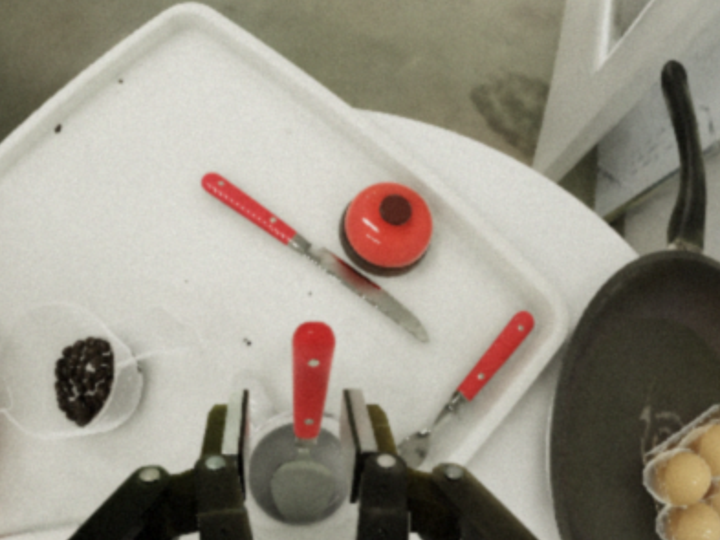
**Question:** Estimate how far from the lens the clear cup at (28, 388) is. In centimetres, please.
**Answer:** 28.5 centimetres

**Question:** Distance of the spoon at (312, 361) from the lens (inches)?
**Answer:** 8.3 inches

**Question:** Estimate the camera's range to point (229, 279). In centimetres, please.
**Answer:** 37.4 centimetres

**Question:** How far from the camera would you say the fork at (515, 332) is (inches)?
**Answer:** 15.1 inches

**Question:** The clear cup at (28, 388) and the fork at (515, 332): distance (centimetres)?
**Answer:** 35.1 centimetres

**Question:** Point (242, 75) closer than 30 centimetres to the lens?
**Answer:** no

